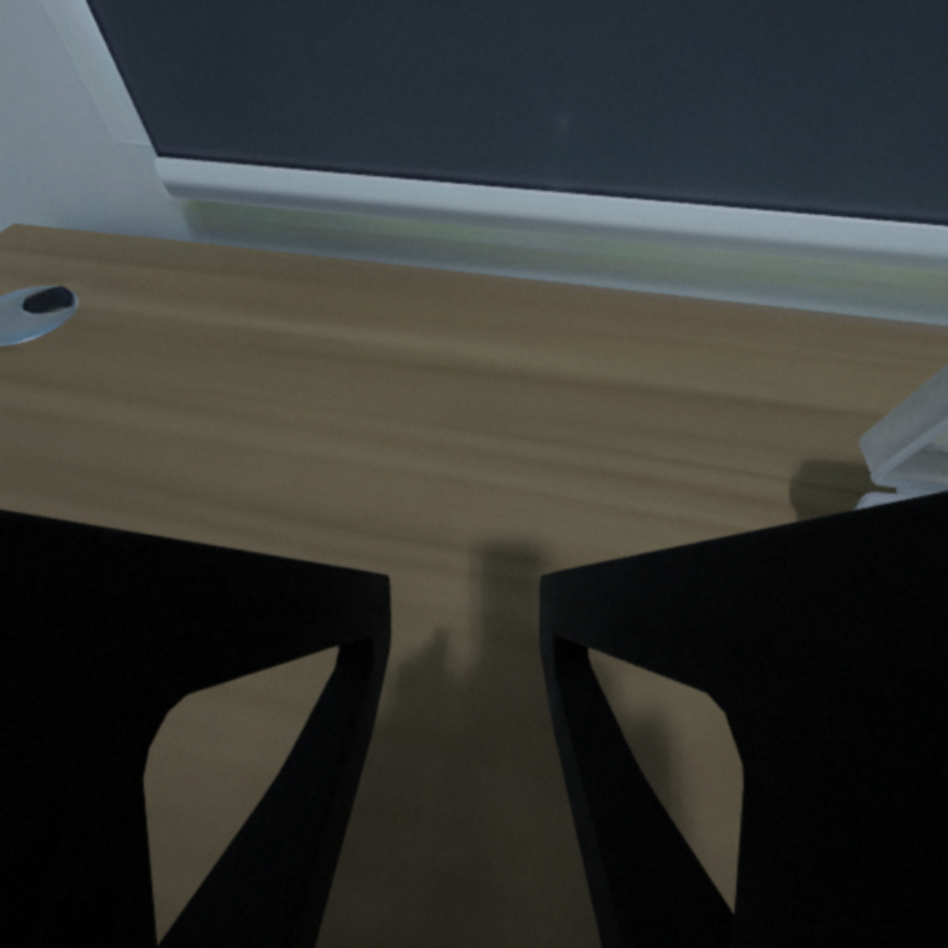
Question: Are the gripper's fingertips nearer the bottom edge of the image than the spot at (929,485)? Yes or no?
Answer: Yes.

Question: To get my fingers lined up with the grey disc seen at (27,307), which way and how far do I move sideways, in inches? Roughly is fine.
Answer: Left by 11 in.

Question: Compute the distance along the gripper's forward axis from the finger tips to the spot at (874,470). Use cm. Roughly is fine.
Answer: 7 cm.

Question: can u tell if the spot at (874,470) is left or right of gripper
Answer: Right.

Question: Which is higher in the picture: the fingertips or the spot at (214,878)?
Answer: The fingertips.

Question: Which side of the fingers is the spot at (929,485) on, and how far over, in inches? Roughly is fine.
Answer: Right by 6 in.

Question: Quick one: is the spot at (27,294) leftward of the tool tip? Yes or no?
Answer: Yes.

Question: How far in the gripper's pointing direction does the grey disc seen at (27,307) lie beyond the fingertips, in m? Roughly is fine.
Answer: 0.21 m.

